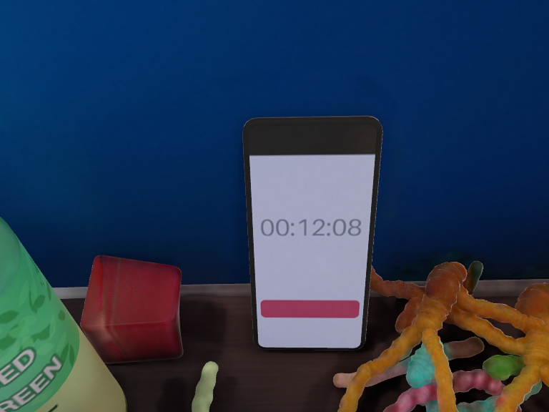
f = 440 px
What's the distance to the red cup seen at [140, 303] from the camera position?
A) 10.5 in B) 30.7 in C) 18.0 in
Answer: A) 10.5 in
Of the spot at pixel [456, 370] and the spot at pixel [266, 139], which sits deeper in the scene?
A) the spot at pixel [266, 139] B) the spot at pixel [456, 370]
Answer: B) the spot at pixel [456, 370]
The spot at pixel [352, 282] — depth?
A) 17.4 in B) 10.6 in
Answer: B) 10.6 in
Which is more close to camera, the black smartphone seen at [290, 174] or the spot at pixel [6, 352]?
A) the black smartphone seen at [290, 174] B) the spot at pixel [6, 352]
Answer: B) the spot at pixel [6, 352]
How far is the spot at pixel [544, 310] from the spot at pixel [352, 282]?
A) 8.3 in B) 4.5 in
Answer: B) 4.5 in
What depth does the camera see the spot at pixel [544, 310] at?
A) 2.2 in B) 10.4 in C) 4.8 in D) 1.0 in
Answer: B) 10.4 in
